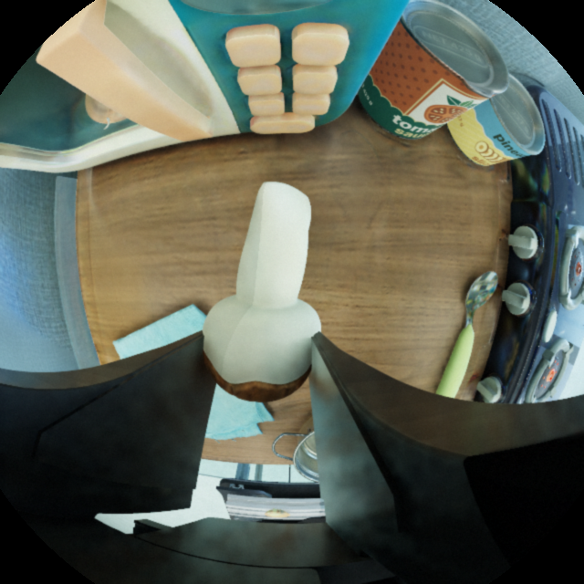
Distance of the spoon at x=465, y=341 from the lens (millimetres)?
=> 163 millimetres
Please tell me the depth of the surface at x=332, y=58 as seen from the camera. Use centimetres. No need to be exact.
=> 5 centimetres
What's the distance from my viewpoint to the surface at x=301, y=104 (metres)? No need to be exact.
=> 0.09 metres
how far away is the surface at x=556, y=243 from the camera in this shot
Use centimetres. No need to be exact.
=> 11 centimetres
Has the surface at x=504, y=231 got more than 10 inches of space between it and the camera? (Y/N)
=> N
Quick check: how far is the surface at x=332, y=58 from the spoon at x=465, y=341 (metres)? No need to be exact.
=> 0.21 metres
